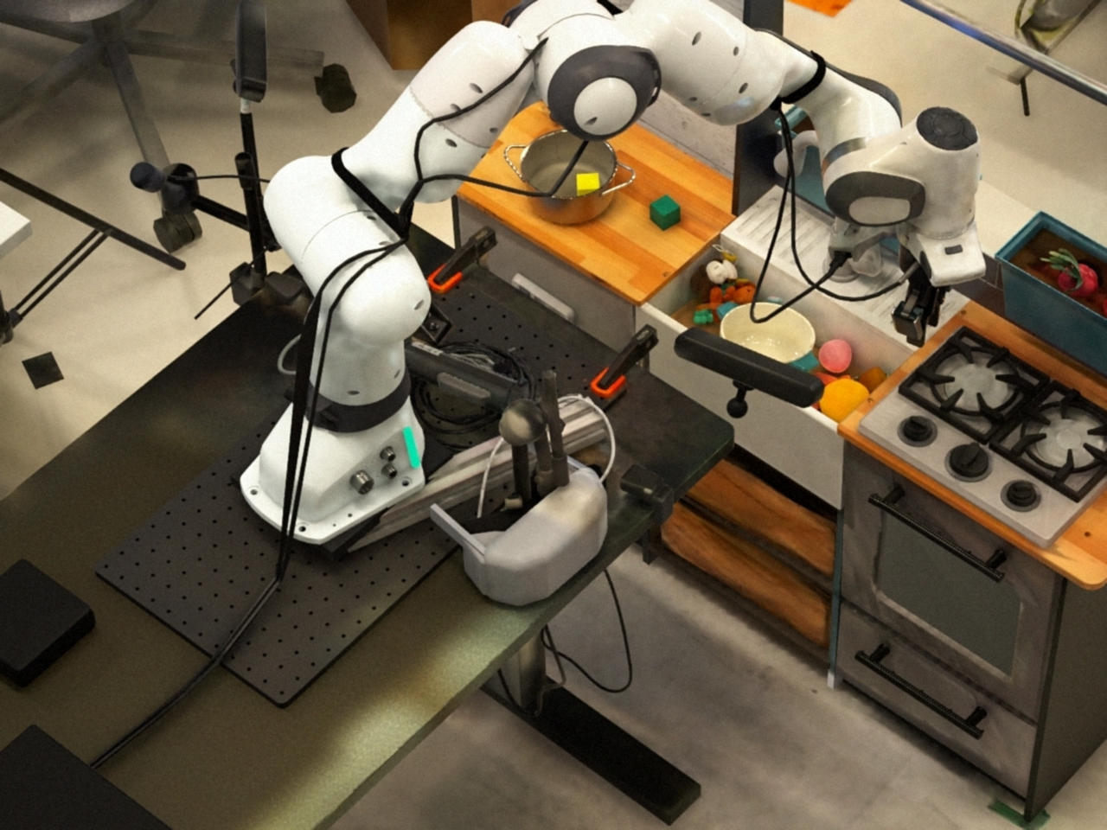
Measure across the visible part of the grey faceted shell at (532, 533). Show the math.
Real span ≈ 17.4 cm
Edge pixels: (463, 560), (606, 506)
Apparent span = √((606 - 463)² + (560 - 506)²) = 153 px
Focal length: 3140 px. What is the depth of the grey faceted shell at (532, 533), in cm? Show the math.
Distance = focal length × real span / apparent span = 3140 × 17.4 / 153 = 357.1 cm
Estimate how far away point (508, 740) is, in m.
4.316
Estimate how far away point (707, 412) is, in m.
3.763
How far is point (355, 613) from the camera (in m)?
3.568
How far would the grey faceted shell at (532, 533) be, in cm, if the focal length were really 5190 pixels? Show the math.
Distance = focal length × real span / apparent span = 5190 × 17.4 / 153 = 590.2 cm
